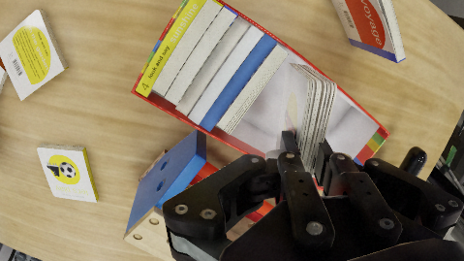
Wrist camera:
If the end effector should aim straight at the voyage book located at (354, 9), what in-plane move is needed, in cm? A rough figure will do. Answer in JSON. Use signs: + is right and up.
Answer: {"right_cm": 8, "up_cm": 11}
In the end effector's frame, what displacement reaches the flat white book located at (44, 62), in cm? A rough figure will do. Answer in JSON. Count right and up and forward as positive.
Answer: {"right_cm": -30, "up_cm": 7, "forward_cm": 8}
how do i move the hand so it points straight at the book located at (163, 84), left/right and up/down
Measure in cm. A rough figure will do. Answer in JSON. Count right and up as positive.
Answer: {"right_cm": -11, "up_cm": 4}
